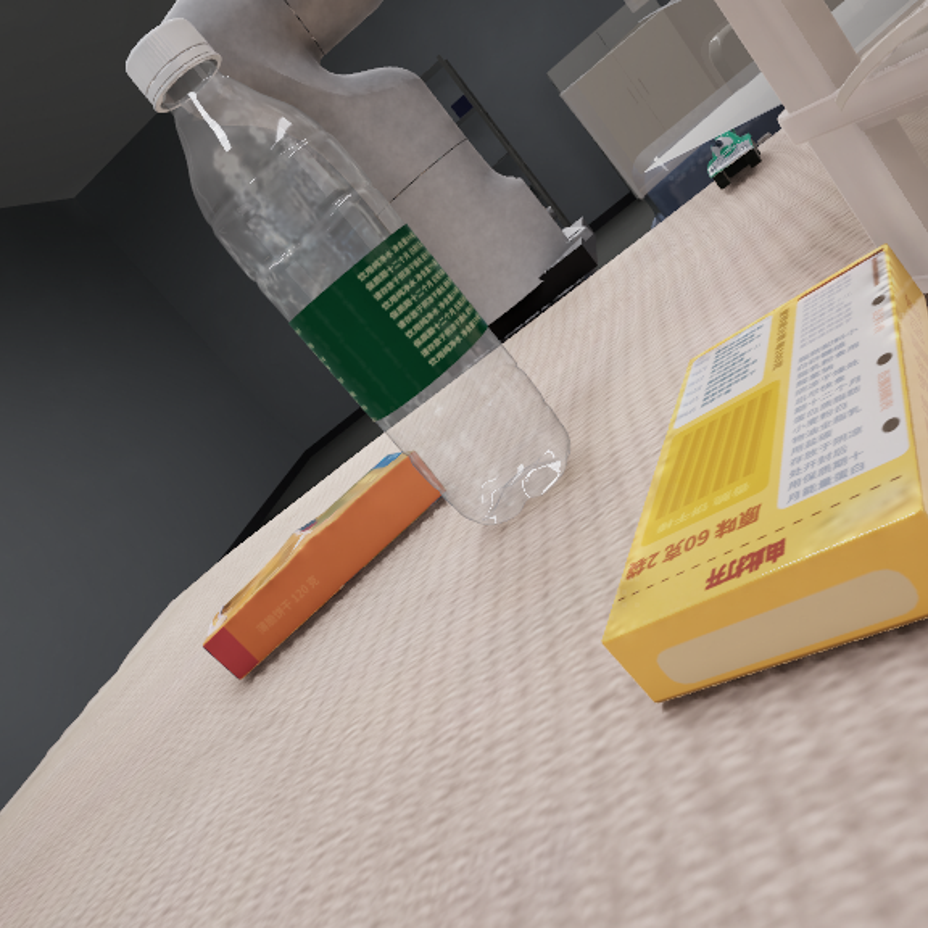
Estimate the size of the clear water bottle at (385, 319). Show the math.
True span ~ 20.8 cm
Edges: (182, 75), (534, 497)
Span in pixels = sqrt((534 - 182)**2 + (497 - 75)**2) = 550 px
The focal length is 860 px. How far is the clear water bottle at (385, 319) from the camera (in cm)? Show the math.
Depth = focal length * true span / span in pixels = 860 * 20.8 / 550 = 32.5 cm
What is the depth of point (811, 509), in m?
0.17
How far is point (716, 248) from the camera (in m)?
0.51
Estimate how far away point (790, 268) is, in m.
0.38
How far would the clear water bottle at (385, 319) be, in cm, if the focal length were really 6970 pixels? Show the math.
Depth = focal length * true span / span in pixels = 6970 * 20.8 / 550 = 263.6 cm
